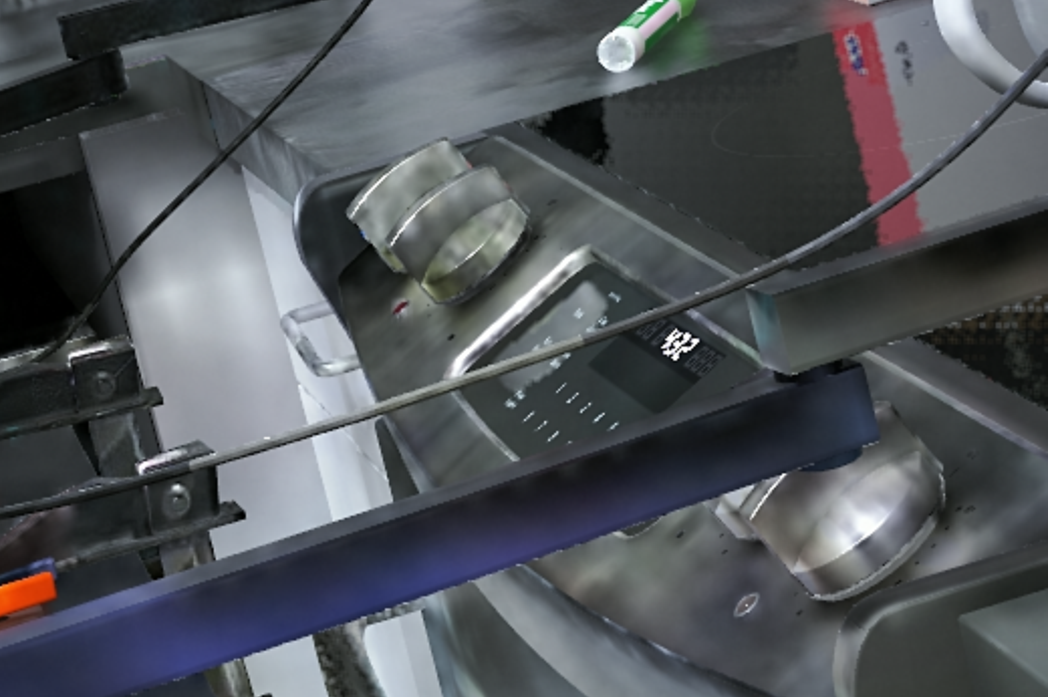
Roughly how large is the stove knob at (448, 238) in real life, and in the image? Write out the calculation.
True size ~ 5.4 cm
Edges: (408, 273), (511, 187)
Apparent size = sqrt((511 - 408)**2 + (273 - 187)**2) = 134 px
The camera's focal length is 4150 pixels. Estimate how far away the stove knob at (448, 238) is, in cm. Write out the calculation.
Depth = focal length * true size / apparent size = 4150 * 5.4 / 134 = 167.2 cm
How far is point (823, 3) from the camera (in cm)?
198.0
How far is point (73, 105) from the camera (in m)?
2.01
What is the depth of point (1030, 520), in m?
1.13
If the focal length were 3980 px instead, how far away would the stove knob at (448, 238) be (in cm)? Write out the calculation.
Depth = focal length * true size / apparent size = 3980 * 5.4 / 134 = 160.4 cm
